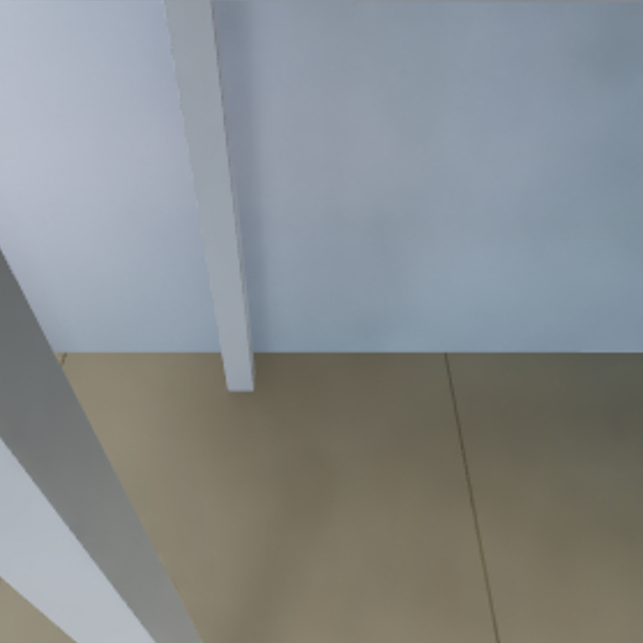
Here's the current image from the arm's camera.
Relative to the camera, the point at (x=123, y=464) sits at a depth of 0.788 metres.
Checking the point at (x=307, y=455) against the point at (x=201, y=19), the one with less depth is the point at (x=201, y=19).
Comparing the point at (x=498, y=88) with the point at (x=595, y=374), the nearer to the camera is the point at (x=498, y=88).
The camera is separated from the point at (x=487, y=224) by 0.791 metres.
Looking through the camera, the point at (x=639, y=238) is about 0.812 metres away.
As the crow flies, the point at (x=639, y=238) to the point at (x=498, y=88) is 0.297 metres.
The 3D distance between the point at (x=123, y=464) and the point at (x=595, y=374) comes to 0.723 metres.
